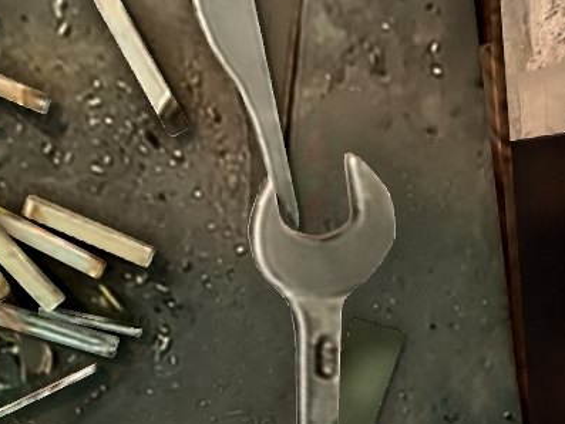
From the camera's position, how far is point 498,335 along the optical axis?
0.184 meters

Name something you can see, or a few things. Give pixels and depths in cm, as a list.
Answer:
- large steel spanner [293,256]: 11.5 cm
- grey knife blade [235,51]: 17.3 cm
- shiny grey bar [2,313]: 18.0 cm

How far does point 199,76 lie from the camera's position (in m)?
0.177

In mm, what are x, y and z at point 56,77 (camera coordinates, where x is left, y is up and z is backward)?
(85, 50, -178)

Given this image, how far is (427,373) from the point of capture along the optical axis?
0.608 feet

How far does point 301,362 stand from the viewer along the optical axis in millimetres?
119

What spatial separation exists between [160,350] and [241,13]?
0.136m

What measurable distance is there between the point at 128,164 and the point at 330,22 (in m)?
0.095

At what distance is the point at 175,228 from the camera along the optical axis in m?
0.182

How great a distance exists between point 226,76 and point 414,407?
157 mm

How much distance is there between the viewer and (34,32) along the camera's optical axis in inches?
6.94

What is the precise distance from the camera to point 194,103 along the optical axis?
17.8cm

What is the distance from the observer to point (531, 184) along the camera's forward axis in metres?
0.389

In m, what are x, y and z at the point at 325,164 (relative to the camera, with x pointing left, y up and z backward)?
(-0.017, 0.019, -0.179)

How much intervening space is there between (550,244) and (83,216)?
38.4cm
